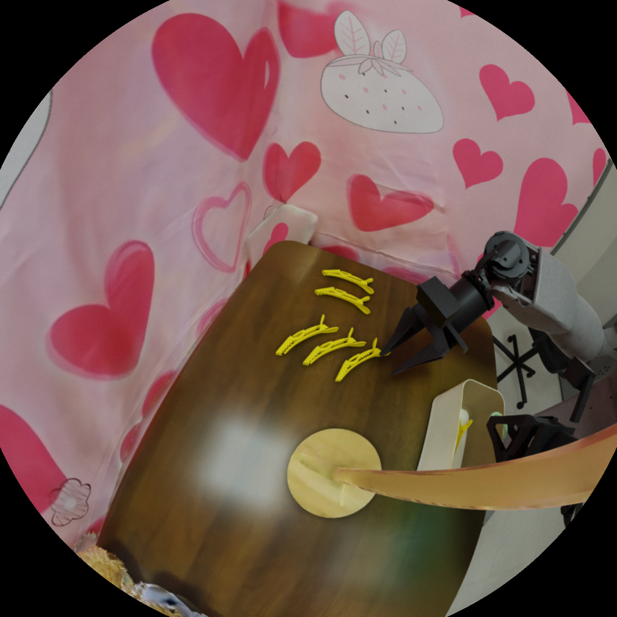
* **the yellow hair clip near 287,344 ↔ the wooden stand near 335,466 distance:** 202 millimeters
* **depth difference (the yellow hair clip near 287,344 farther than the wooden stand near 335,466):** 102 millimeters
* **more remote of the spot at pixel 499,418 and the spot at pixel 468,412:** The spot at pixel 468,412
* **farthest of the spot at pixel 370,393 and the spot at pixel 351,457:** The spot at pixel 370,393
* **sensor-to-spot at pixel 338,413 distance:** 323 millimeters
